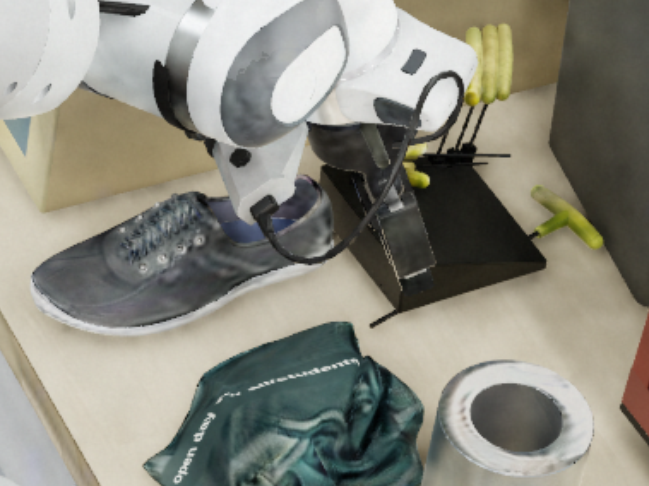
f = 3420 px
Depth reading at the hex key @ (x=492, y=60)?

2.60 m

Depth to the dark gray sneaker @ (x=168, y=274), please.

2.49 m

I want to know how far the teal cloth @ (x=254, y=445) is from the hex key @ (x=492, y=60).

0.39 m

